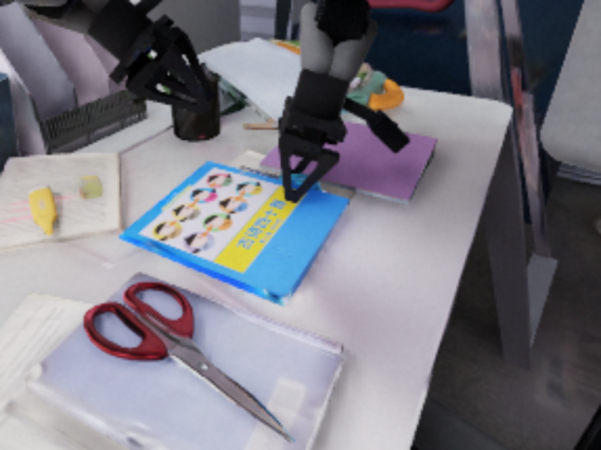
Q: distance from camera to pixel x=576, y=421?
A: 1.176 metres
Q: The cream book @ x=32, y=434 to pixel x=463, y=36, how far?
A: 1.711 metres
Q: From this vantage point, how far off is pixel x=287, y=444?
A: 0.298 metres
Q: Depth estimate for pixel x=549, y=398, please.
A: 1.222 metres
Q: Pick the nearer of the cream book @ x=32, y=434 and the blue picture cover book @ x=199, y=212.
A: the cream book
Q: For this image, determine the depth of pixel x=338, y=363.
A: 0.359 metres
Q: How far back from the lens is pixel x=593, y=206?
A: 2.007 metres
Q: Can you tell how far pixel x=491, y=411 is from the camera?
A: 1.178 metres
